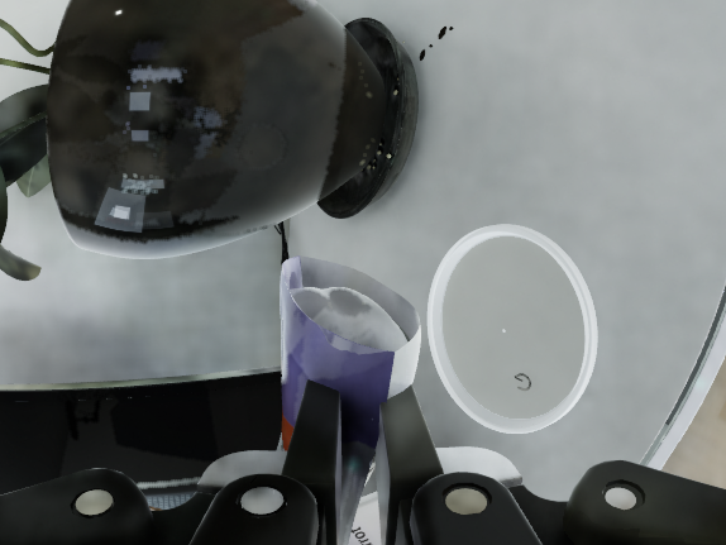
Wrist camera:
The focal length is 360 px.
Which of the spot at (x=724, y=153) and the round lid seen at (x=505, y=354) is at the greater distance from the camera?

round lid seen at (x=505, y=354)

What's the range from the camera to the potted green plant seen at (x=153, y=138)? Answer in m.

0.143

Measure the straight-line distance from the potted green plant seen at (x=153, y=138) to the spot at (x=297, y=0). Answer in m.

0.124

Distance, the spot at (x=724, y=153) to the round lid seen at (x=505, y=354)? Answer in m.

0.151

